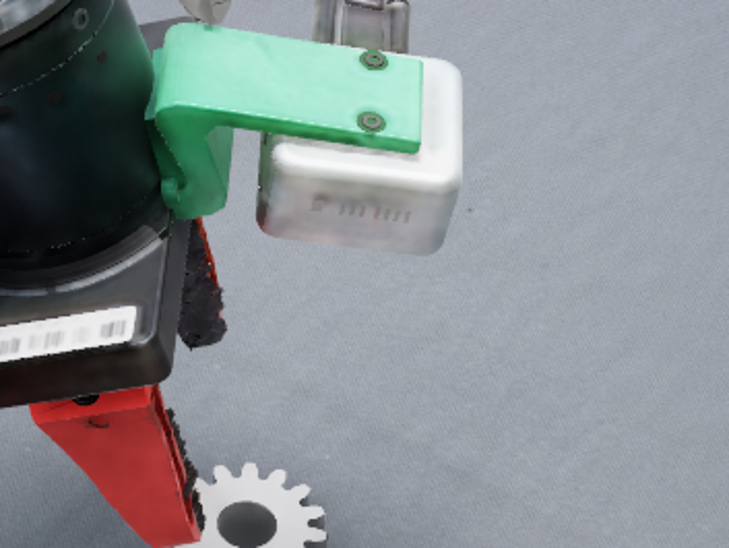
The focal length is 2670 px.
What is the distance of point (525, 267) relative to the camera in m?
0.803

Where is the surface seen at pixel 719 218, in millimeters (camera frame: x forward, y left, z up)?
(825, -109, 17)

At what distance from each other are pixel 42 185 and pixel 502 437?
0.227m

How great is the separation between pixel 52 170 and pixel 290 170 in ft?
0.166

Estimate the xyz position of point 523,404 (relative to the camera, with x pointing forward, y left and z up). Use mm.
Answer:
(765, -45, -37)

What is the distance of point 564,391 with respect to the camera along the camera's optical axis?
77.0 cm

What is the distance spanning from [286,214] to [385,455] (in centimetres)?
17.9

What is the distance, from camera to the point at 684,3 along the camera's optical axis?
0.896 metres

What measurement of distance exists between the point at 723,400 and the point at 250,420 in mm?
137

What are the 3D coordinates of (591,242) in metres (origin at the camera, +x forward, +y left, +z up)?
(0.813, -0.069, 0.009)

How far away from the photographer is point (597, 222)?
32.26 inches

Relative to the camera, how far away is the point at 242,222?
2.645 ft

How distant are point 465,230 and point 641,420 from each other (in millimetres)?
87

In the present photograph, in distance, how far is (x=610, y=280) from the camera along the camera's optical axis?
2.633 ft

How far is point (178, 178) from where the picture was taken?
23.11 inches

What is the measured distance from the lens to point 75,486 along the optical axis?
2.394ft

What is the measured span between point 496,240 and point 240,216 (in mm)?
78

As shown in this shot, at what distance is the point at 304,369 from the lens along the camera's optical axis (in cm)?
76.7
